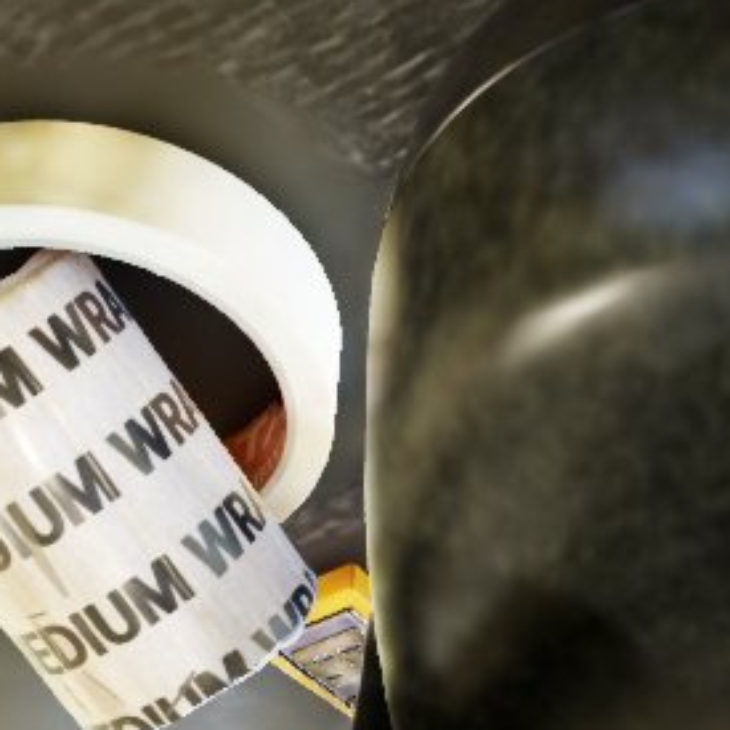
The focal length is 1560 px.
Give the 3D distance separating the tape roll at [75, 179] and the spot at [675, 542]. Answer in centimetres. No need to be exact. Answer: 19 centimetres
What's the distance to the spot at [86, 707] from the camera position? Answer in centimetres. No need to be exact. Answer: 28 centimetres
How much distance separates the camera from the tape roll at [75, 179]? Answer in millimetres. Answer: 264 millimetres
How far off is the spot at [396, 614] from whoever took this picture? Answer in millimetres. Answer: 98 millimetres
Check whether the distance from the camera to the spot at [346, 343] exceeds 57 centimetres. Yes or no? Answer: no
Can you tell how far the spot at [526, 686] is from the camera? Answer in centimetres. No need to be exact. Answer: 10 centimetres
